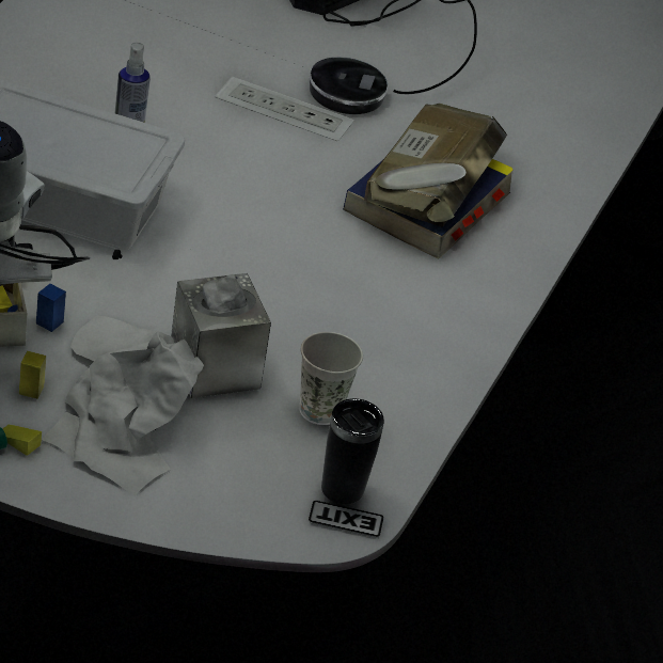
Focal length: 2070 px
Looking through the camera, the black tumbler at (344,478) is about 282 cm away.
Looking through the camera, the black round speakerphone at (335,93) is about 358 cm away.
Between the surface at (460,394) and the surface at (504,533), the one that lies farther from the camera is the surface at (504,533).
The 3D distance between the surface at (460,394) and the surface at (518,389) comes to 111 cm.
